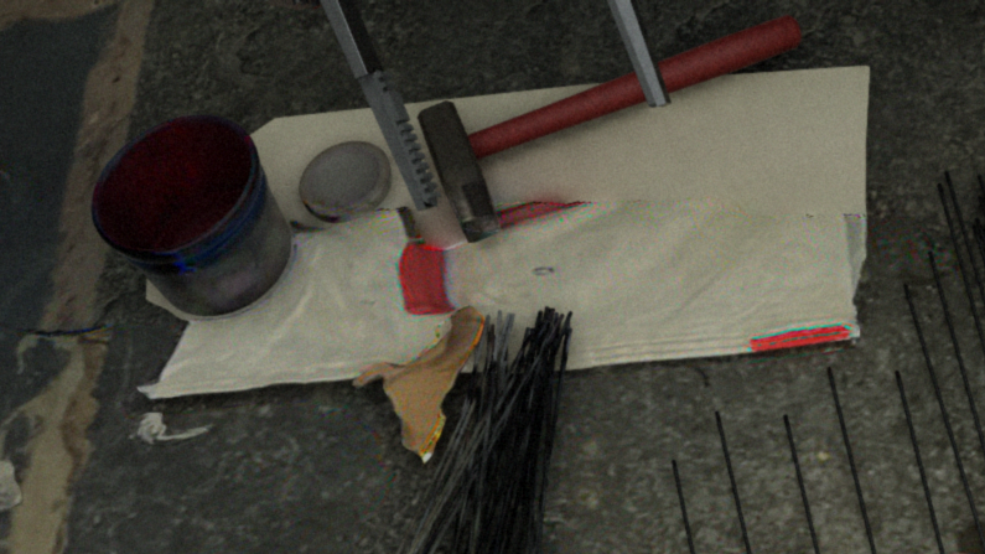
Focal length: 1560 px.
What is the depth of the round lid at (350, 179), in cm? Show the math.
Real size ≈ 5.9 cm
Edges: (303, 203), (389, 160)
Apparent size = √((389 - 303)² + (203 - 160)²) = 96 px
Distance from the camera = focal length · real size / apparent size = 1560 · 5.9 / 96 = 95.9 cm
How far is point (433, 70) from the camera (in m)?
1.024
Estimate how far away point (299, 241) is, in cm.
96.8
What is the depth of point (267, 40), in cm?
107.9
